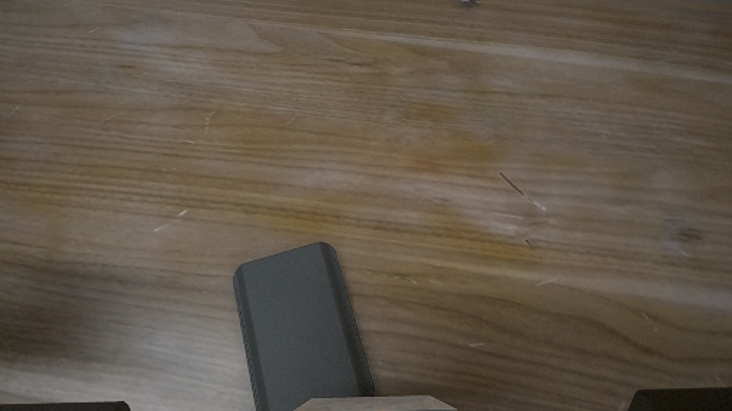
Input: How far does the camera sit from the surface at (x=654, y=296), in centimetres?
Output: 23.2 centimetres
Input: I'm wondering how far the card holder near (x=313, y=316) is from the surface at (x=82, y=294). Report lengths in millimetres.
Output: 142 millimetres
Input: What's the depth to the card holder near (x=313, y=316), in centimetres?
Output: 21.8 centimetres
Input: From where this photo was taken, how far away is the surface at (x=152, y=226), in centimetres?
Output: 24.4 centimetres
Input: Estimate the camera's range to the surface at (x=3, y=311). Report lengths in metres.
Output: 0.224 metres
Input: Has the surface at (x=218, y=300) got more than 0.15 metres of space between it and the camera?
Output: yes
